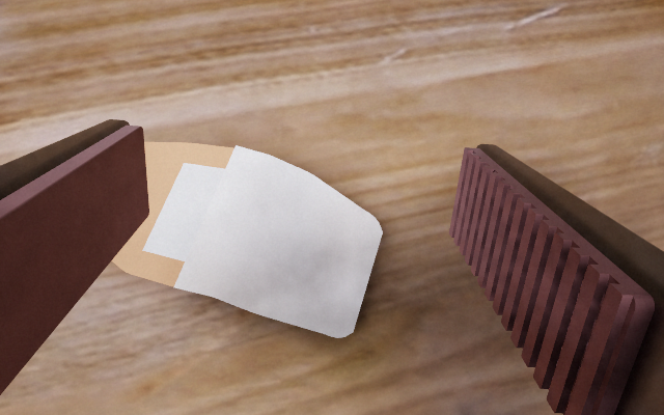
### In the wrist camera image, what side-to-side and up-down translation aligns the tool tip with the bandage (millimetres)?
To aim the arm at the bandage, jog it 27mm to the left and 36mm down.

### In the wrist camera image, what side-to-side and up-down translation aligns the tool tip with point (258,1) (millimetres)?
To aim the arm at point (258,1), jog it 20mm to the left and 36mm up.

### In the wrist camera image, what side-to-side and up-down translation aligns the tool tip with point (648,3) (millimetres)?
To aim the arm at point (648,3), jog it 148mm to the right and 36mm up.

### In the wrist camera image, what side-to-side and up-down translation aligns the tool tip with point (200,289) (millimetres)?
To aim the arm at point (200,289), jog it 34mm to the left and 48mm down.

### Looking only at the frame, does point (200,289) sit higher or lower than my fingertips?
In the frame, point (200,289) appears lower than the fingertips.

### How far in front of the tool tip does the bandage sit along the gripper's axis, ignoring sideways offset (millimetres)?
The approach depth from the fingertips to the bandage is about 39mm.

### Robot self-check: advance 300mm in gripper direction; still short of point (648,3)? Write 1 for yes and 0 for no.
0

